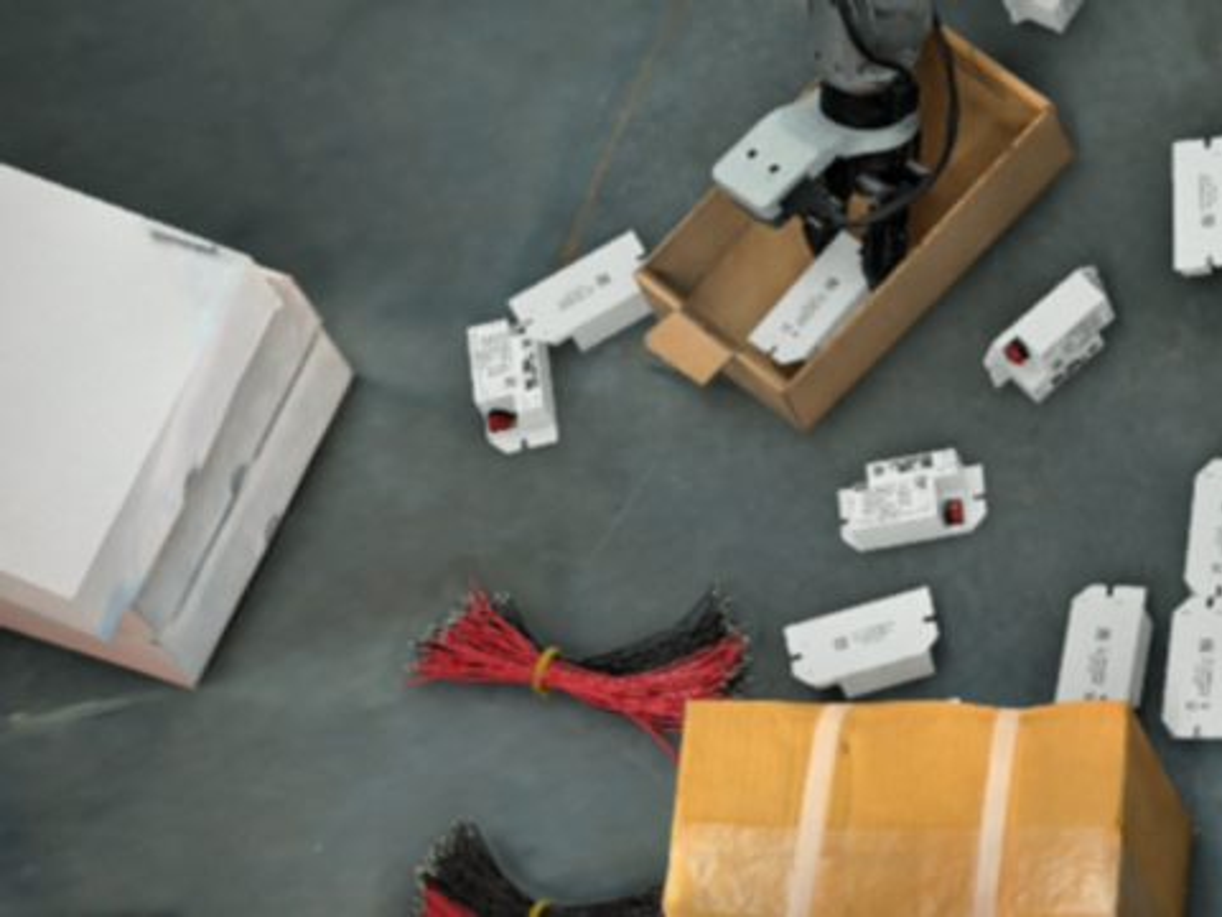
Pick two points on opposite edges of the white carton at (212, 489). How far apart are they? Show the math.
True size ≈ 22.0 cm
Edges: (154, 639), (294, 280)
Apparent size = √((294 − 154)² + (639 − 280)²) = 385 px
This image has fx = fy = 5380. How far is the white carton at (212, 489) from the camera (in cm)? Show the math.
Depth = focal length × true size / apparent size = 5380 × 22.0 / 385 = 307.4 cm
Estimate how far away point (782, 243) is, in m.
3.113
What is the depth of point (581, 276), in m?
3.110
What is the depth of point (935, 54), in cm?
310.2
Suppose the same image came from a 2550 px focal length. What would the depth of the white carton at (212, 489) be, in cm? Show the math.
Depth = focal length × true size / apparent size = 2550 × 22.0 / 385 = 145.7 cm
